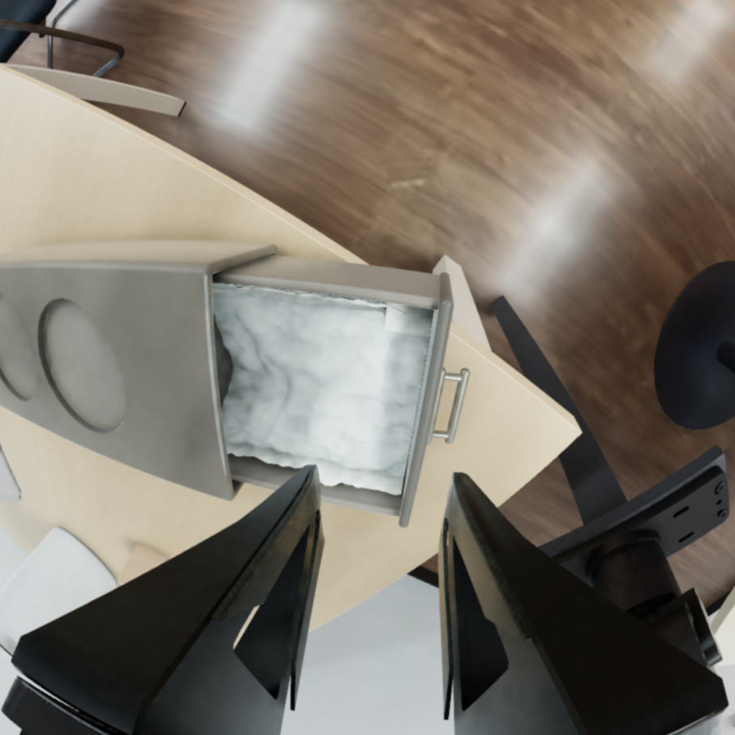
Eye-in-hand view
> For this photo, is the grey box near 54,327 or point 553,279 closer to the camera? Answer in a sentence.
Comparing the grey box near 54,327 with point 553,279, the nearer to the camera is the grey box near 54,327.
> Which is more close to camera, point 389,550 or point 238,404? Answer in a sentence.
For point 389,550 versus point 238,404, closer to the camera is point 238,404.
> Which lies at a shorter distance from the camera: point 324,37 or point 675,487? Answer in a sentence.
Of point 324,37 and point 675,487, the shallower in depth is point 675,487.
